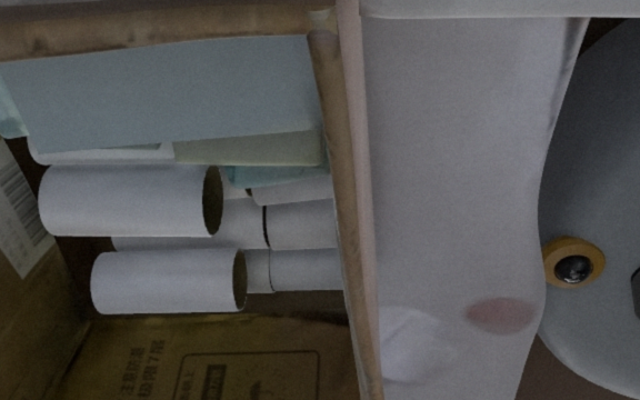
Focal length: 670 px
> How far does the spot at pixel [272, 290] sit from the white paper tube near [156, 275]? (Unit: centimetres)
I'd say 9.6 centimetres.
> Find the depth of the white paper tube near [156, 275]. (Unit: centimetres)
Maybe 45.0 centimetres.
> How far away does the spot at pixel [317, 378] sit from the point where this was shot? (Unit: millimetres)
About 436 millimetres.
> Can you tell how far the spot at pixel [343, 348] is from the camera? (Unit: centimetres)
45.1 centimetres from the camera.
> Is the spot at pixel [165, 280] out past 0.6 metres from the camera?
no
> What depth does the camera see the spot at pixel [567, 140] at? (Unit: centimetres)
Around 73.1 centimetres.
